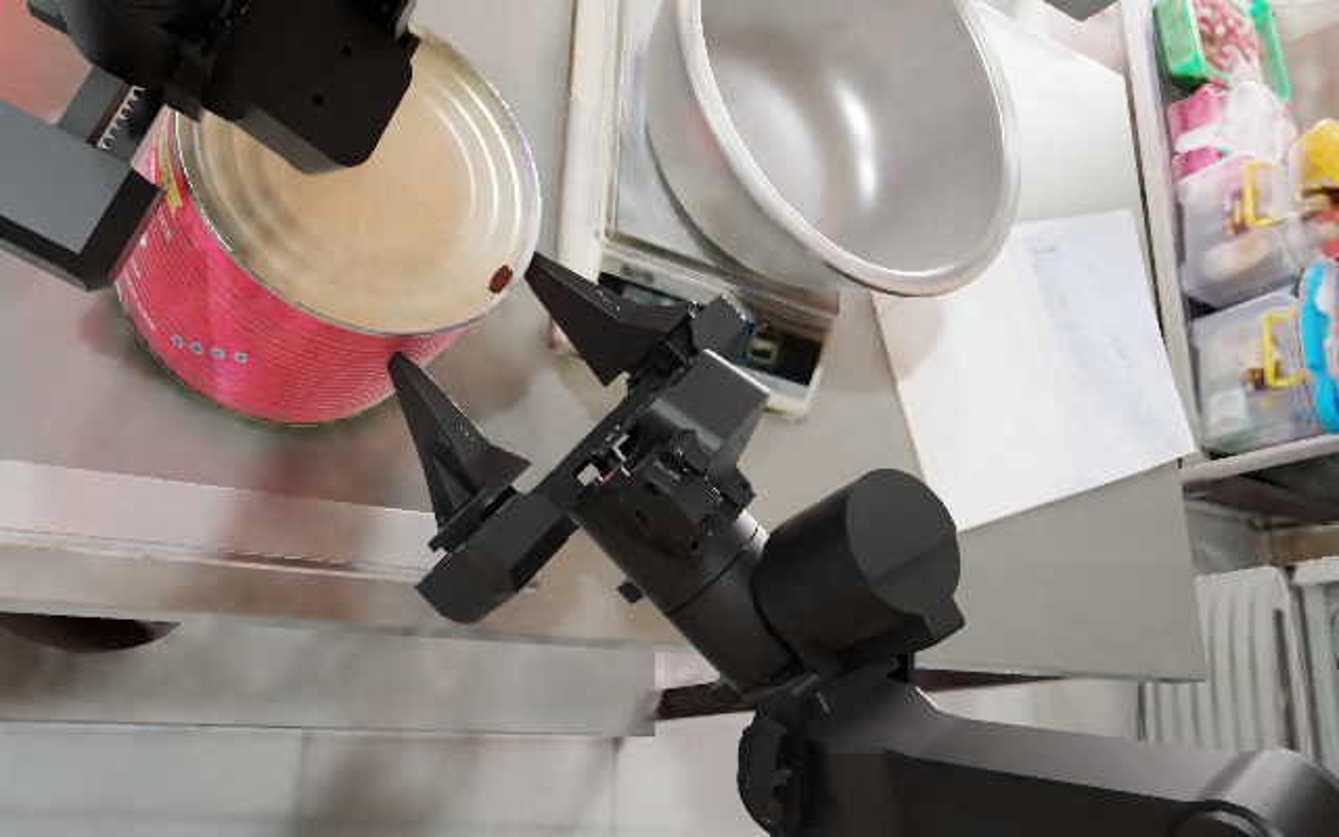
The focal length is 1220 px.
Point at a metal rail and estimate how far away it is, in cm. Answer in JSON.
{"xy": [312, 526], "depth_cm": 55.6}
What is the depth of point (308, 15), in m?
0.40
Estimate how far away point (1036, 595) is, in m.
0.86
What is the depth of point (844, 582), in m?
0.45
